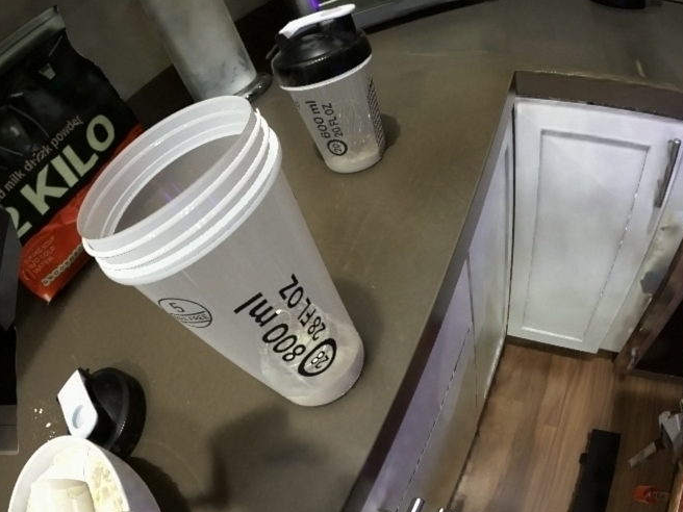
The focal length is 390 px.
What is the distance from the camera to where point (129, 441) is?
266 mm

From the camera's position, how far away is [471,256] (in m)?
0.408

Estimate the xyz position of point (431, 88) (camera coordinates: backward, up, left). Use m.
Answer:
(-0.478, 0.225, -0.119)

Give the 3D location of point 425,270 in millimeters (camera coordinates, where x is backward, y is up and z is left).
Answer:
(-297, -11, -65)

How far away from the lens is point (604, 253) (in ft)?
2.096

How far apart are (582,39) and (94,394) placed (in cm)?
79.5

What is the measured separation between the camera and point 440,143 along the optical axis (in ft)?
1.294

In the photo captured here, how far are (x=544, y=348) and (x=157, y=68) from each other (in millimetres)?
1296

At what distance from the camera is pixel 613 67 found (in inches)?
15.92

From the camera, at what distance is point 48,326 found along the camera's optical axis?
0.426 metres

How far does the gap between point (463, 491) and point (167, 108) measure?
1.199 metres

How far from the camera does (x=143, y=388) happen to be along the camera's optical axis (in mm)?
309

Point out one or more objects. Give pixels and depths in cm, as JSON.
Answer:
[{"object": "black bottle lid", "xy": [112, 420], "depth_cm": 26.5}, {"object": "open blender bottle", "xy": [242, 270], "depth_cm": 14.3}]

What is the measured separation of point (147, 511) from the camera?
0.181 metres

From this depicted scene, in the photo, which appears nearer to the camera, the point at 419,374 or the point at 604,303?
the point at 419,374

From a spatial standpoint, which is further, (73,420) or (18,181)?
(18,181)

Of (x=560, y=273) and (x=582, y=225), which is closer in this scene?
(x=582, y=225)

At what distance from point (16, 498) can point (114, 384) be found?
0.142 meters
